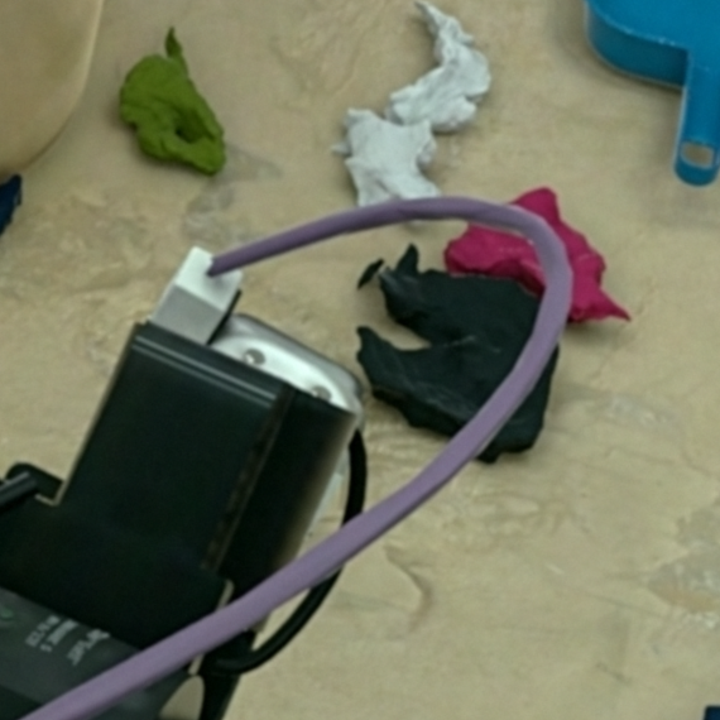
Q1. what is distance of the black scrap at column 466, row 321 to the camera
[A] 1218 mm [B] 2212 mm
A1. [A] 1218 mm

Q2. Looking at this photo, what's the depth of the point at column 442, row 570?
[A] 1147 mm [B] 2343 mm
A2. [A] 1147 mm

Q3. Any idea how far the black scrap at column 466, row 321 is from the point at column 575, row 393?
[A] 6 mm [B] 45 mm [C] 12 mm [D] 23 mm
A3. [B] 45 mm

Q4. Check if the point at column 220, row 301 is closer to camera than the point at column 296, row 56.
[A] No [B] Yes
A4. [B] Yes

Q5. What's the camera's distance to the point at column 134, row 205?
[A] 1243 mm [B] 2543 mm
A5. [A] 1243 mm

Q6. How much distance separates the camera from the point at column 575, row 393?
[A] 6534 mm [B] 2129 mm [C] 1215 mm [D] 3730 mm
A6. [C] 1215 mm

